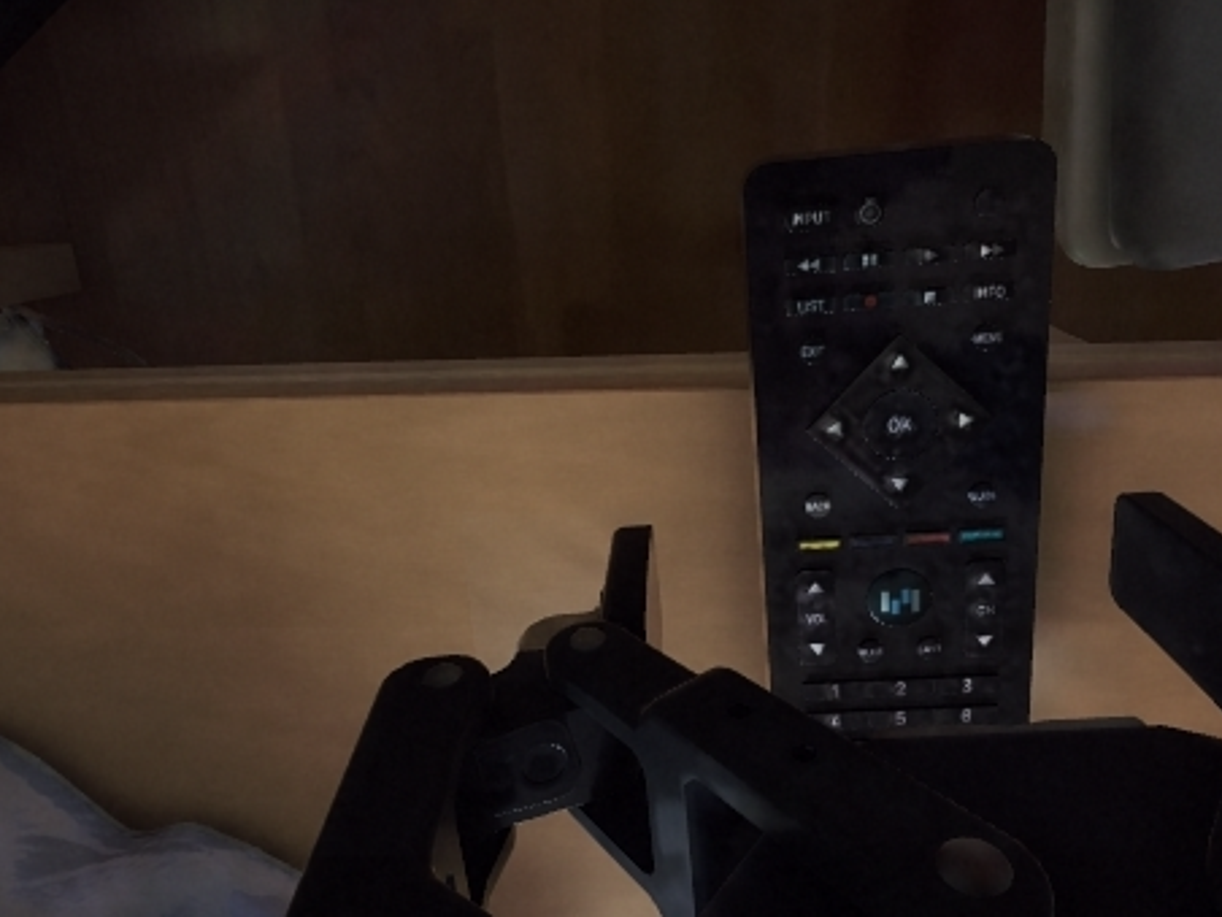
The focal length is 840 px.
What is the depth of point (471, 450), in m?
0.197
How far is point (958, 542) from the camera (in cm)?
16.8
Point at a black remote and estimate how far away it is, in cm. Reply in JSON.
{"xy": [890, 507], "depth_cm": 16.7}
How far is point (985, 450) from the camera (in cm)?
16.3
